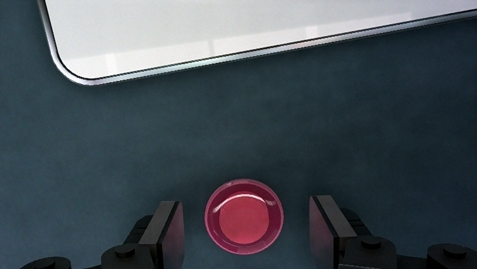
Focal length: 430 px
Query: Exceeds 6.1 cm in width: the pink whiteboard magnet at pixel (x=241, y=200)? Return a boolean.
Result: false
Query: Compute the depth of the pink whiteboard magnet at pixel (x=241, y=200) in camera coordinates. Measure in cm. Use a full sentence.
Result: Seen from the camera, the pink whiteboard magnet at pixel (x=241, y=200) lies at a depth of 16.1 cm.
